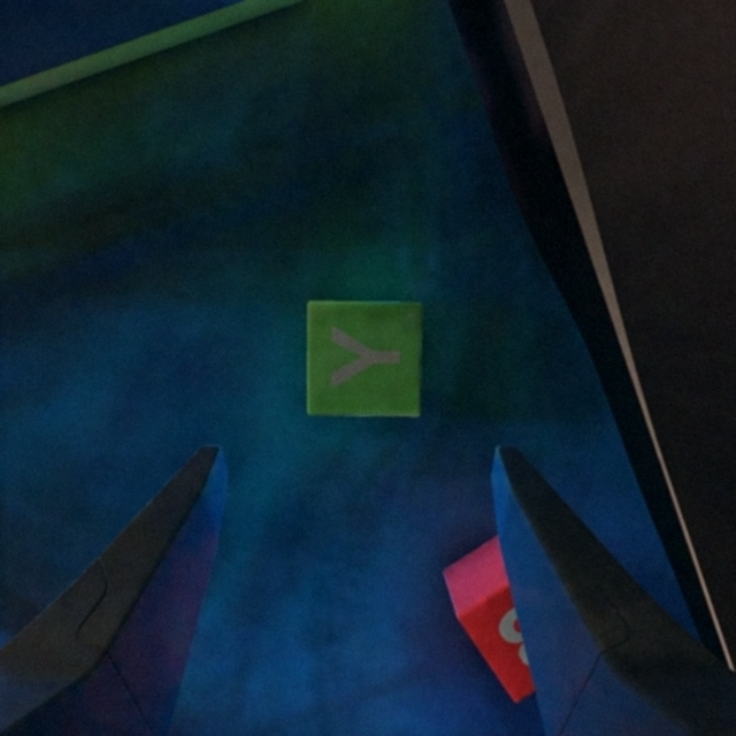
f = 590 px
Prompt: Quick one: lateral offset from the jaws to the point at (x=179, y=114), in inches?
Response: 2.1 in to the left

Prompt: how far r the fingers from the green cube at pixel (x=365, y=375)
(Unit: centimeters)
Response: ~2.8 cm

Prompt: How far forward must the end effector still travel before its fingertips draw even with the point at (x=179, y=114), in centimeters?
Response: ~9.5 cm

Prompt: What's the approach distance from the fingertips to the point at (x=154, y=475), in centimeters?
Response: ~3.4 cm

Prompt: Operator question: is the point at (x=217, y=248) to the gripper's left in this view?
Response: yes

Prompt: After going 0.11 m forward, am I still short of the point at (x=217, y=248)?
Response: no

